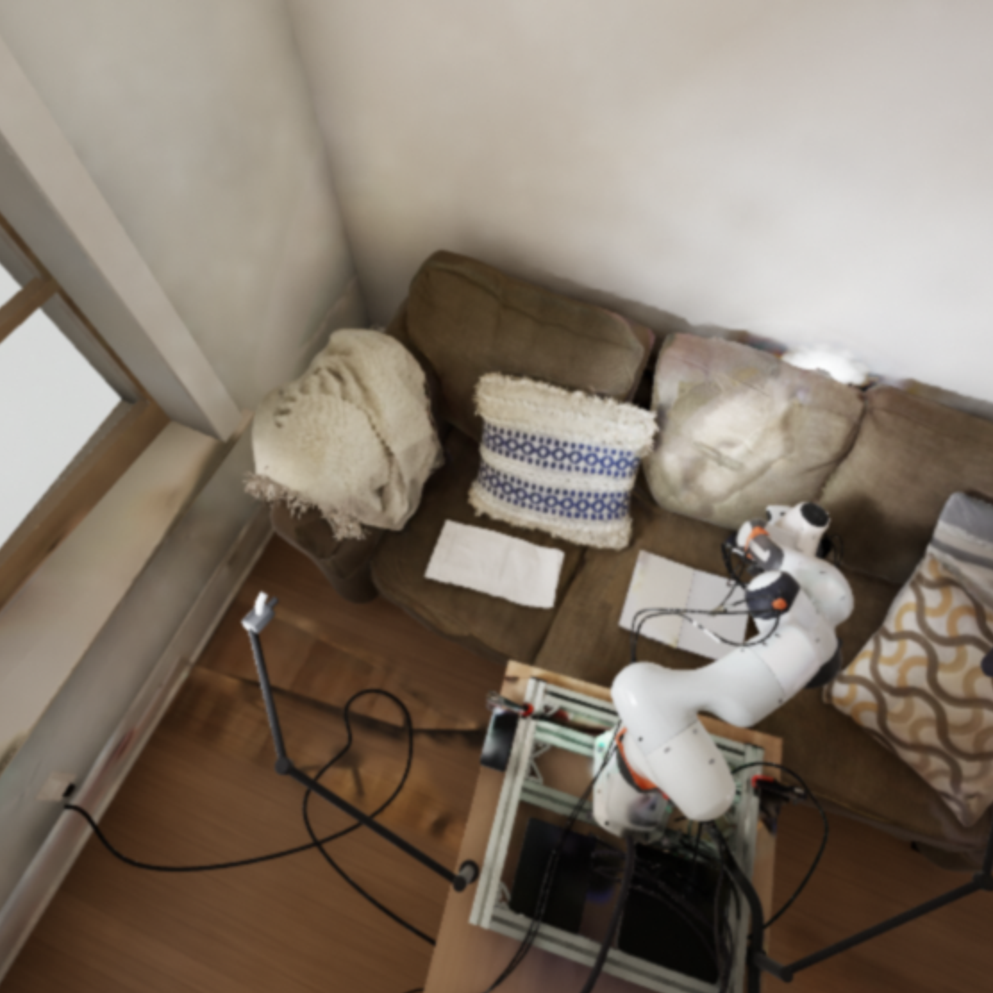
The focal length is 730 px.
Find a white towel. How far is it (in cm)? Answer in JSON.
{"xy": [456, 561], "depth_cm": 200.0}
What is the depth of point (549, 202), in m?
1.926
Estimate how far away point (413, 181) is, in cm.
205.6
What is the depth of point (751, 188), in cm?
165.2
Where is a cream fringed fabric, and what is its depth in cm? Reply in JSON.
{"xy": [374, 442], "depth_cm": 195.4}
